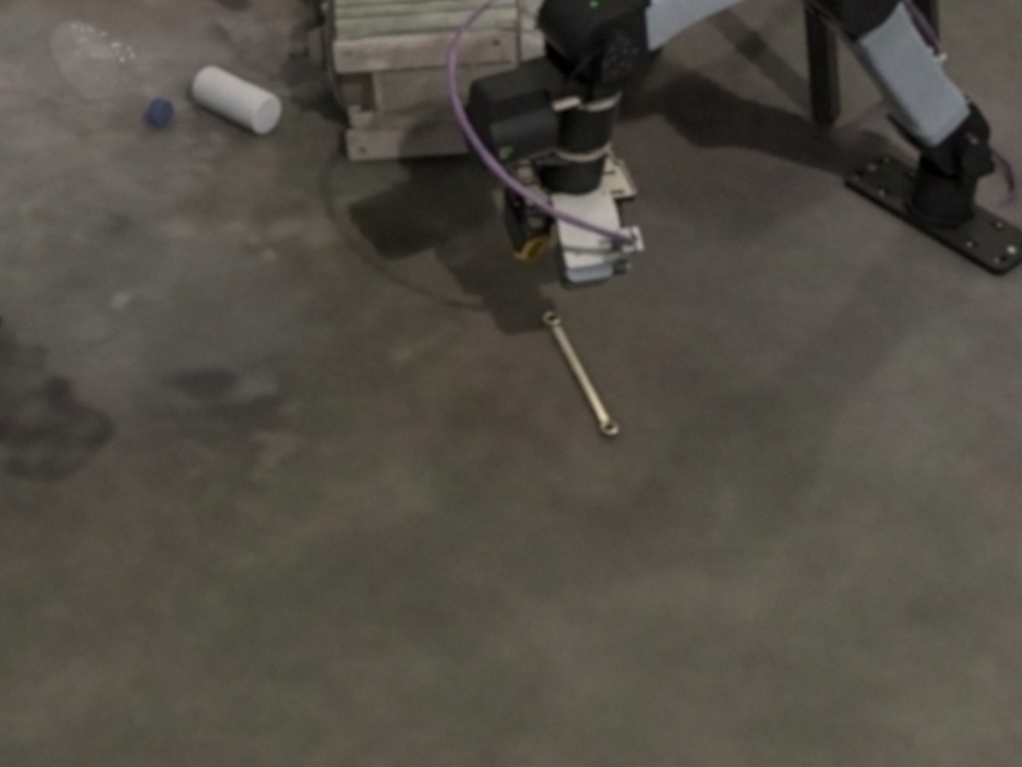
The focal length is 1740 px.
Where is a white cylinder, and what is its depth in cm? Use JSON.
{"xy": [256, 116], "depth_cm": 182.9}
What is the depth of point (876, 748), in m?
1.263
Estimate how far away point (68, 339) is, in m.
1.598
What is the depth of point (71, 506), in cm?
143.8
